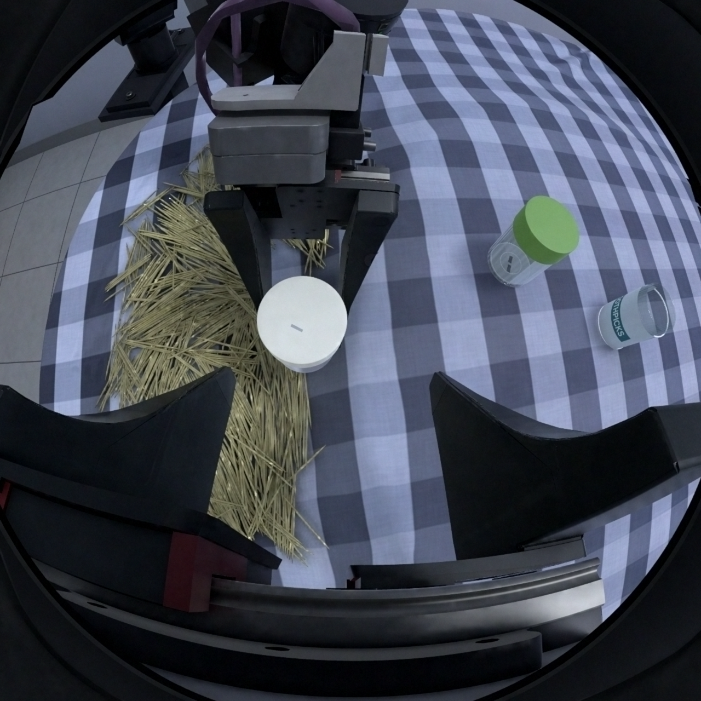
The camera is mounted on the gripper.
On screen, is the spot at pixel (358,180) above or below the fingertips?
above
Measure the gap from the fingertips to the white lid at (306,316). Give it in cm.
roughly 5.8 cm
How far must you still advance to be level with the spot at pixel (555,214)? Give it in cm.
roughly 13.8 cm
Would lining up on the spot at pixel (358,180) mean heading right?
yes
